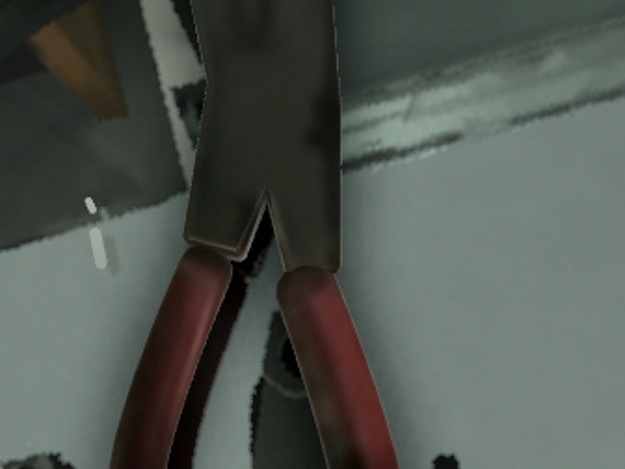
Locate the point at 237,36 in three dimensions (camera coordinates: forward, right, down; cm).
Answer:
(13.1, -1.3, -3.5)

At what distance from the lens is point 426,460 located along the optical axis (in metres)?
0.14

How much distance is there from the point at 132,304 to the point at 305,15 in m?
0.06

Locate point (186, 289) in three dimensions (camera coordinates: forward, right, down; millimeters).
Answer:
(123, -21, 9)

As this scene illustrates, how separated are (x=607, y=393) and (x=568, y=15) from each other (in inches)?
2.93

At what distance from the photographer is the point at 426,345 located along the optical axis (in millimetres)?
146

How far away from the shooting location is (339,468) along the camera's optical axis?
0.12m

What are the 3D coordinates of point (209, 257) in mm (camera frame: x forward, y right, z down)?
(125, -17, 4)

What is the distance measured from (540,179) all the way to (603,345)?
3.3 centimetres

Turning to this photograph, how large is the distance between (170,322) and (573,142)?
0.09 m

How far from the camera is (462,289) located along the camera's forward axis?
14.7 cm

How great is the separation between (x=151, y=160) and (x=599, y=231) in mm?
88

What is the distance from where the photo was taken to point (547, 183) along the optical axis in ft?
0.49

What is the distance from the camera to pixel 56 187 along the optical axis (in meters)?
0.15

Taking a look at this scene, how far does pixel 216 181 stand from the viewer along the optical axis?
12.8 centimetres

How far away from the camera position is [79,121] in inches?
5.82

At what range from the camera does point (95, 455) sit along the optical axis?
0.458 feet

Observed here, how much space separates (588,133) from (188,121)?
79 mm
